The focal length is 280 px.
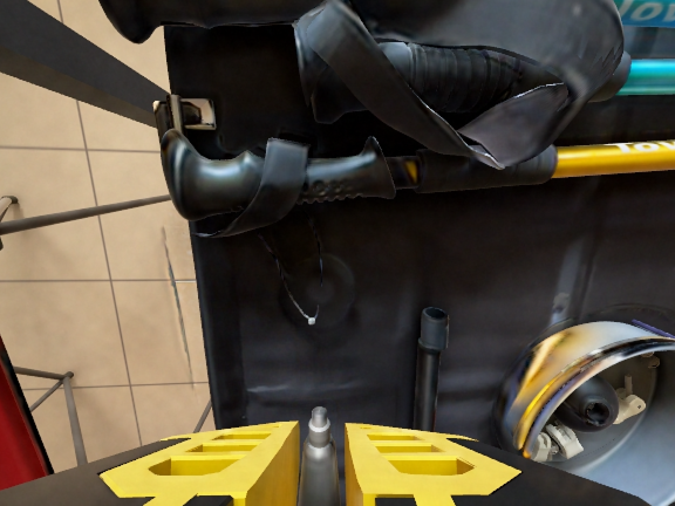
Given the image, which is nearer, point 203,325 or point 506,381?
point 203,325

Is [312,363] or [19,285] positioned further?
[19,285]

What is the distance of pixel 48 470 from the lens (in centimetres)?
24.5

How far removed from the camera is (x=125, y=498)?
2.6 centimetres

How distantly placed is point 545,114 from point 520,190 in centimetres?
7.6

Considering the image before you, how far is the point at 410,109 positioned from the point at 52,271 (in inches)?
34.95

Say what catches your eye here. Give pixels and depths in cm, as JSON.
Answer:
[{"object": "yellow trekking pole", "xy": [251, 177], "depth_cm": 13.3}]

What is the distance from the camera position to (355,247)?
7.14 inches

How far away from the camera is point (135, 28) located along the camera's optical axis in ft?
0.377

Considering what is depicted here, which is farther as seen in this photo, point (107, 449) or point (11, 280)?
point (107, 449)

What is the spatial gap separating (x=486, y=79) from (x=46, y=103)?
821mm

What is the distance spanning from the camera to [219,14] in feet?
0.398

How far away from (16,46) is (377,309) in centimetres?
31.0

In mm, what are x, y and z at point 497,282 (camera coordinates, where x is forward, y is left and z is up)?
(200, -114, -21)

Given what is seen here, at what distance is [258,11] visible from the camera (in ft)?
0.404

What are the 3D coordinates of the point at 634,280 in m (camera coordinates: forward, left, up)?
(0.212, -0.221, -0.020)

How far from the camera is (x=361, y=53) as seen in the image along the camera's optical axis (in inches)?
3.76

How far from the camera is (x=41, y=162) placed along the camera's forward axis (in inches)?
22.61
